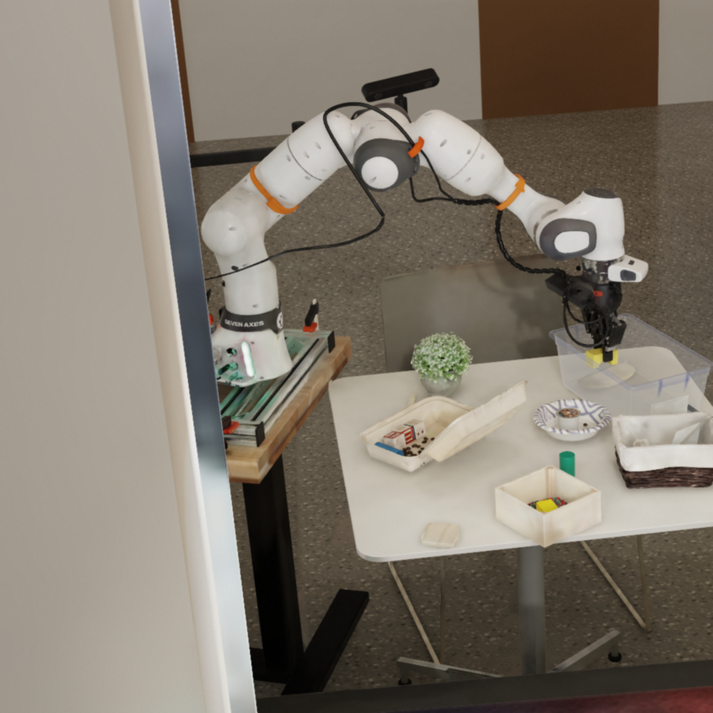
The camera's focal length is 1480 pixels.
Find the distance between the wooden box at [540, 487] and the camera. I need it in m. Roughly is fine. Answer in JSON. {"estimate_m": 2.7}
Find the distance between the beige takeout container at [440, 411] and the camera. I need it in m. Roughly is fine. Answer in JSON. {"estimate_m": 3.0}
Find the distance between the green potted plant at [445, 380] and the camera. I need it in m. Roughly is fine. Answer in JSON. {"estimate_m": 3.1}
Find the distance between the point at [485, 617] and the camera. I need it in m. Roughly is fine. Answer in JSON. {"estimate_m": 3.6}
Find the distance between the white patterned bowl at [596, 422] and the camera. I need it in m. Roughly is fine. Answer in JSON. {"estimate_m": 2.9}
Find the distance between the point at [245, 591] and the camera. I need it in m. Roughly is fine. Answer in JSON. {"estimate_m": 3.8}
